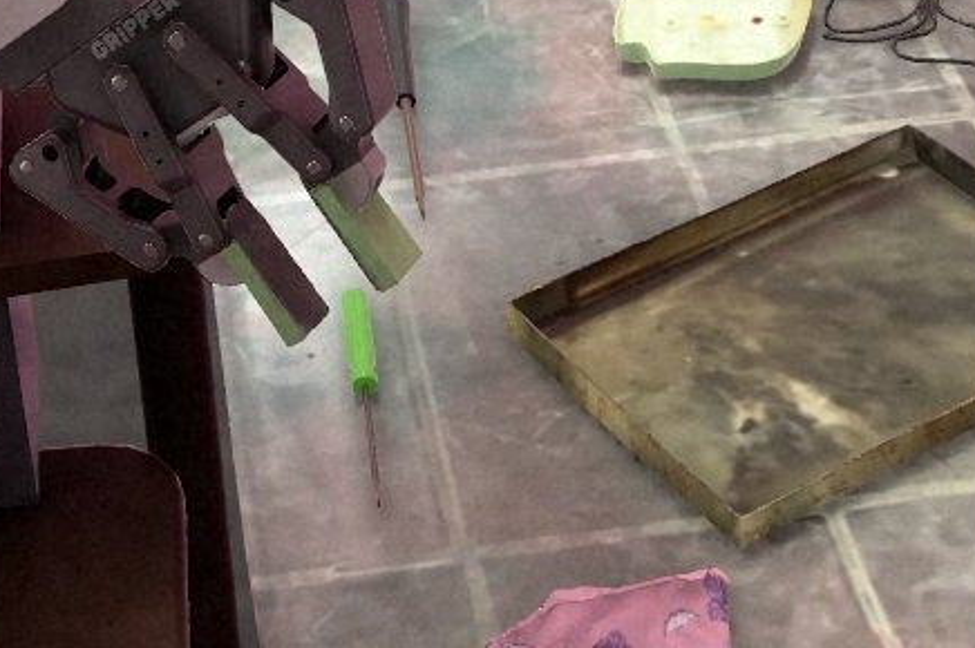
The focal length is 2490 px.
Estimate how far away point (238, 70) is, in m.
0.764
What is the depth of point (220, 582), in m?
1.531
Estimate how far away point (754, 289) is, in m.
1.055
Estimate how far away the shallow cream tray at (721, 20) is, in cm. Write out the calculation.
Physical size ≈ 9.5 cm
Edges: (614, 20), (806, 20)
Size in pixels = 806 - 614 = 192 px
Distance from the camera = focal length * physical size / size in pixels = 2490 * 9.5 / 192 = 123.2 cm
